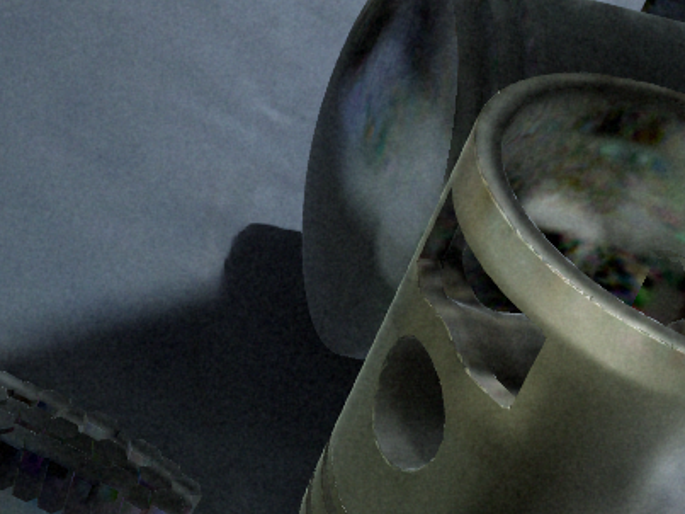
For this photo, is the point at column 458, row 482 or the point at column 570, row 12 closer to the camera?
The point at column 458, row 482.
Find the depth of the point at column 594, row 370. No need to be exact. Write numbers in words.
Twenty-three centimetres.
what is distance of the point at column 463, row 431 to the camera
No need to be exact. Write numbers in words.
Twenty-four centimetres.
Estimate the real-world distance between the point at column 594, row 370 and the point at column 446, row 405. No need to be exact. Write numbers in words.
Two centimetres.
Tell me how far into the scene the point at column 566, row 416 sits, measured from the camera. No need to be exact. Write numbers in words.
Twenty-three centimetres.
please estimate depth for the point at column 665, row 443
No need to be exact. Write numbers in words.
Twenty-three centimetres.
